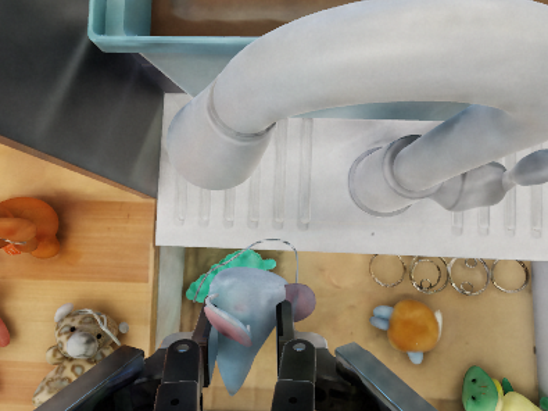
the tap lever at x=543, y=167 distance from lens: 178 mm
distance from camera to the faucet at x=516, y=50: 67 mm
the orange toy at x=419, y=328 range from camera: 333 mm
